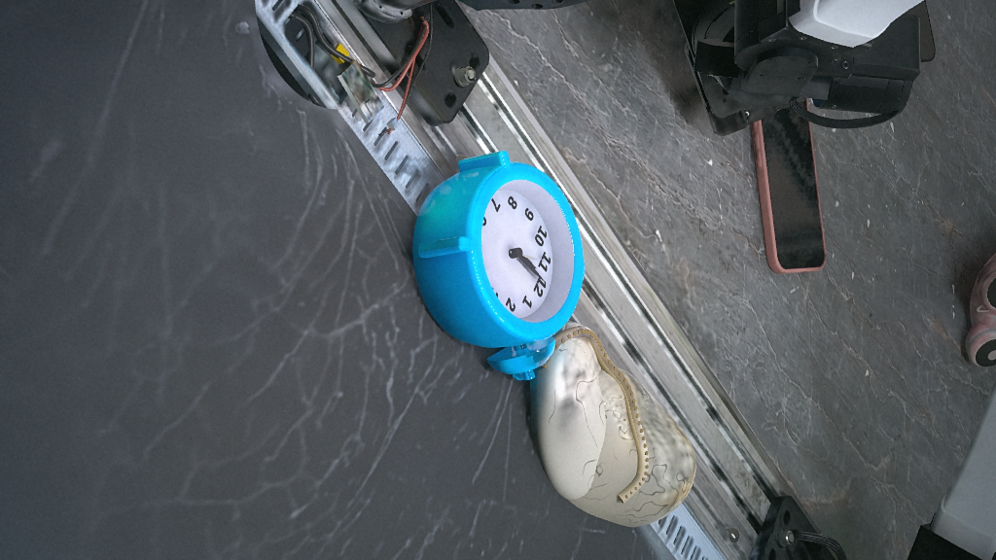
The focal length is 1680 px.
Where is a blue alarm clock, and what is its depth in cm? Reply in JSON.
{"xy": [467, 231], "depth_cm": 93.9}
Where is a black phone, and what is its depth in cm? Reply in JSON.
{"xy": [793, 138], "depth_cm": 129.7}
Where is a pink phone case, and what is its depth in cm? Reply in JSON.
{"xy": [764, 214], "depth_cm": 126.3}
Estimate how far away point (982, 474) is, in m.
1.15
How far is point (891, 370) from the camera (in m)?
1.39
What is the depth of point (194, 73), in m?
0.86
